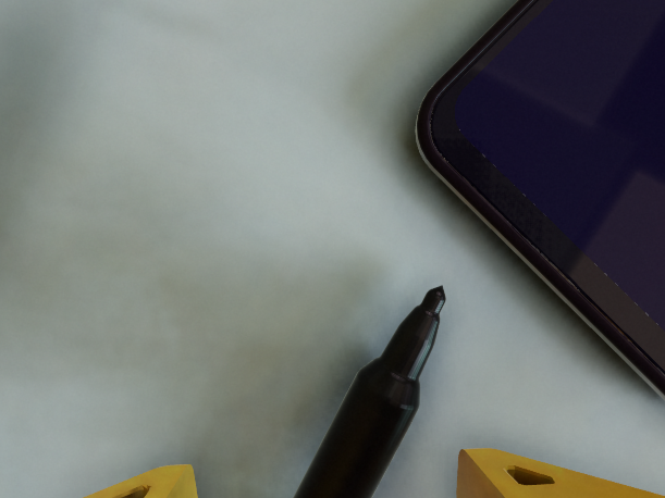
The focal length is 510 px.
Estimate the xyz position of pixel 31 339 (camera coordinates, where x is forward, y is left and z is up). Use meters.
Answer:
(0.110, 0.066, -0.020)

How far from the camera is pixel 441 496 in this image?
3.99 inches

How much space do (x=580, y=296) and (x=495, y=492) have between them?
33 millimetres

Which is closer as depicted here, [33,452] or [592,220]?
[592,220]

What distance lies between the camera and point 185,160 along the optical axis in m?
0.102

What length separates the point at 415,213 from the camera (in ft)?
0.317

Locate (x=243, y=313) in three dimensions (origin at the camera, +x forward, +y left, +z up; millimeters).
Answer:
(105, 19, -13)

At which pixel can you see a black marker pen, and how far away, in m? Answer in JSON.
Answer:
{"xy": [377, 387], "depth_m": 0.088}

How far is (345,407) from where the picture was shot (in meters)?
0.092

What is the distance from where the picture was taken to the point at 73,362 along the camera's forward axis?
109mm

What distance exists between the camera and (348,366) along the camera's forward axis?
10.3 cm

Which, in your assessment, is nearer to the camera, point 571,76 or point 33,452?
point 571,76

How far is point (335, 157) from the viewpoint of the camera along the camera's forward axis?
0.321 feet

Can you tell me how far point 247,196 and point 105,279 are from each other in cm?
3.7

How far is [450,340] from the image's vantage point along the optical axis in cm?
9.9

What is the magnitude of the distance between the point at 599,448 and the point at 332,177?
70 millimetres

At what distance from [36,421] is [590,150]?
4.81 inches
